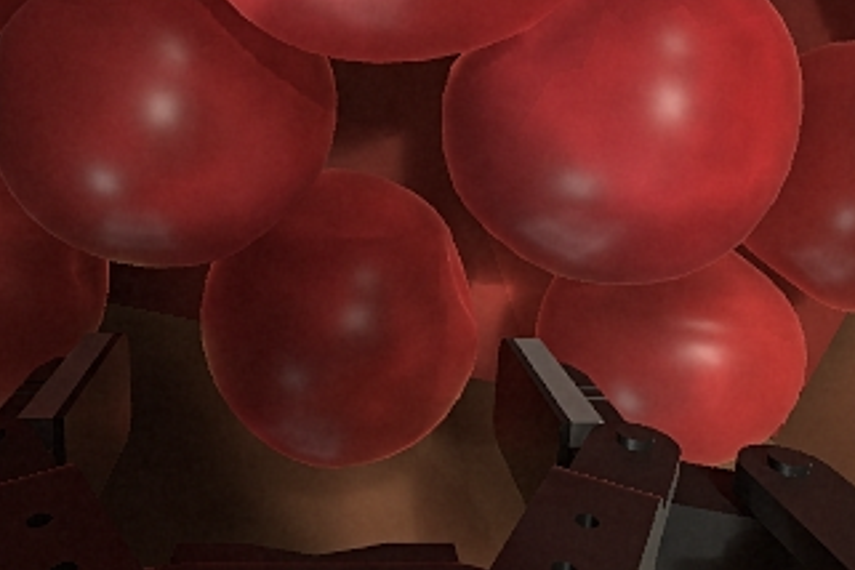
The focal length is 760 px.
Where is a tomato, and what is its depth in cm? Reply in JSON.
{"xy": [355, 286], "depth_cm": 14.4}
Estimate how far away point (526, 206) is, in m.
0.142
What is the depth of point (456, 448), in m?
0.196
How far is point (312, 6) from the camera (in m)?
0.107
